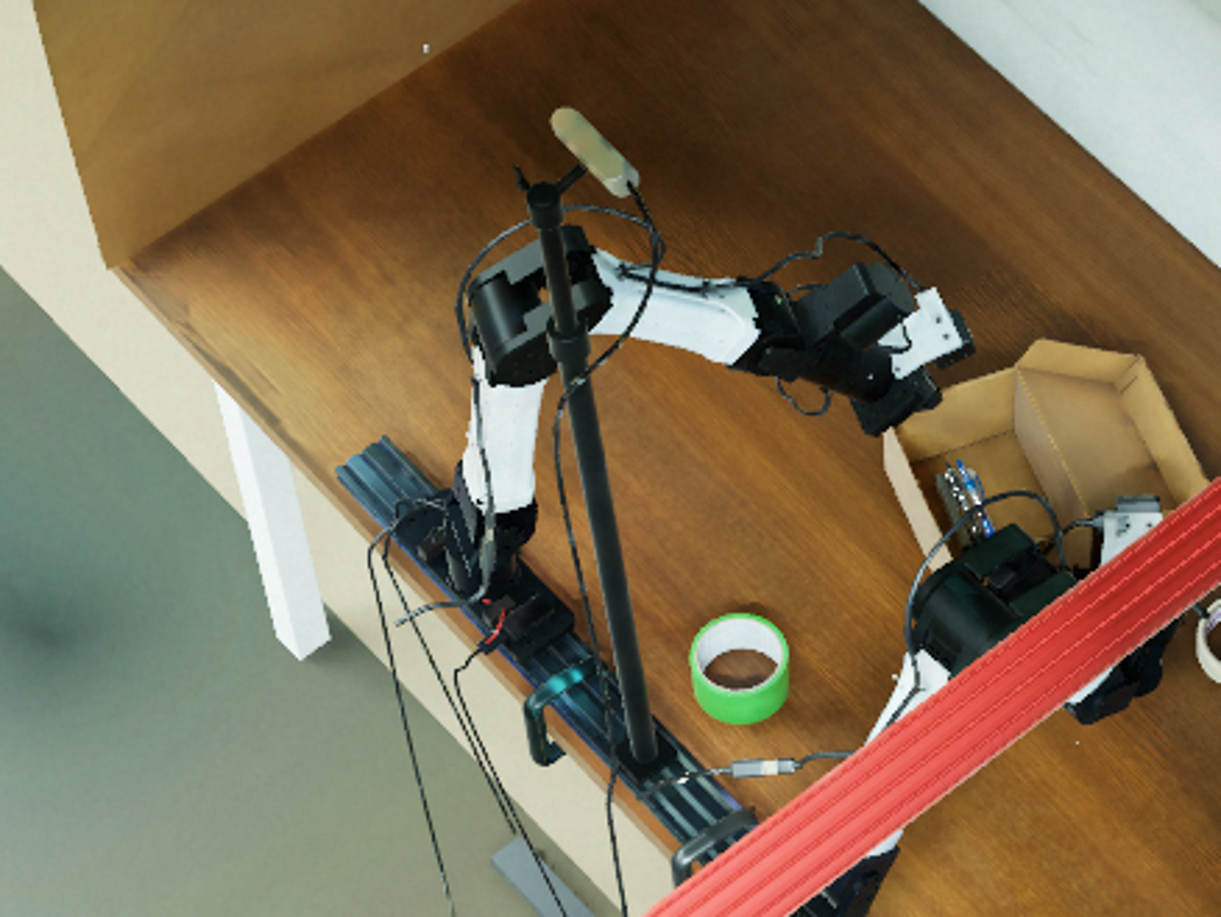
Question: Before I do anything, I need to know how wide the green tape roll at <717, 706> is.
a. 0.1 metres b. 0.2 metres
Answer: a

